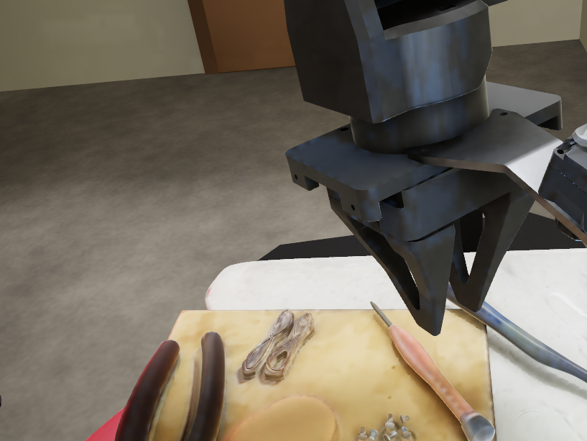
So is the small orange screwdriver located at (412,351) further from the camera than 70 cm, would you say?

No.

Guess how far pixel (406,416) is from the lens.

33.0 cm.

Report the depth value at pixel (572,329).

37.9 cm.

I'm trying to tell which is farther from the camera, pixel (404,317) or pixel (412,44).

Pixel (404,317).

